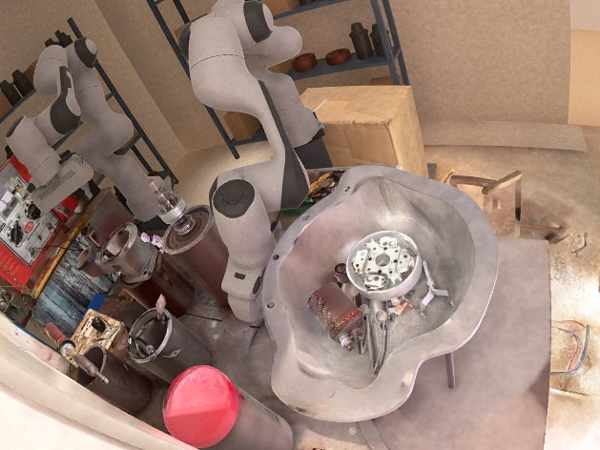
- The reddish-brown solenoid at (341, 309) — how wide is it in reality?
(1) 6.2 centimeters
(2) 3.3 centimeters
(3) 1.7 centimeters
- (1)
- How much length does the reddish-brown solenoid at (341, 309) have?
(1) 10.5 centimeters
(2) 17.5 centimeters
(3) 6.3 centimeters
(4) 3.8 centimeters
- (1)
